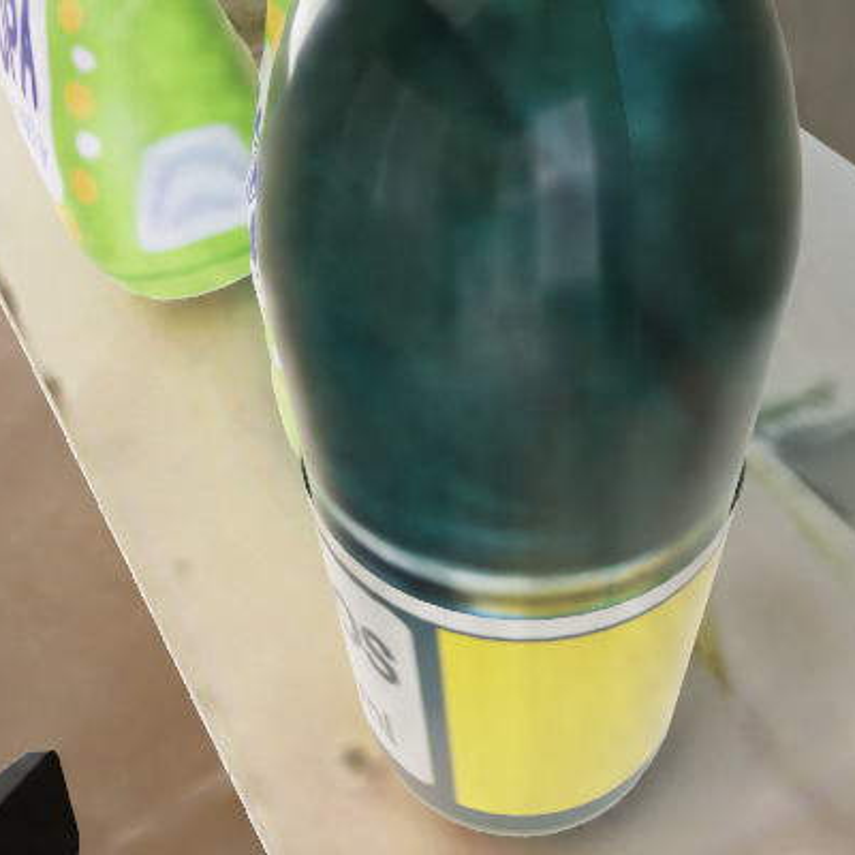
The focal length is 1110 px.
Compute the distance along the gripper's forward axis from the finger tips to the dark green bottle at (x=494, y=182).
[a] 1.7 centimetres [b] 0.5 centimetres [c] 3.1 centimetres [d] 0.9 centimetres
c
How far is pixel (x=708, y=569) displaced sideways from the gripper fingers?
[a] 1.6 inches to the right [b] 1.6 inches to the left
a
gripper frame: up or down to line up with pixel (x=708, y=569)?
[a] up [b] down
b
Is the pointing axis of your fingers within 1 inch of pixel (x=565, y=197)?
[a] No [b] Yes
a
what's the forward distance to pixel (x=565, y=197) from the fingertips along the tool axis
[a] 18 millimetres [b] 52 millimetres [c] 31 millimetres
c
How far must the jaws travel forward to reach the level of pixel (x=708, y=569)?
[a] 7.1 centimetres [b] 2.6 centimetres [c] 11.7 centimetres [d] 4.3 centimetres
a
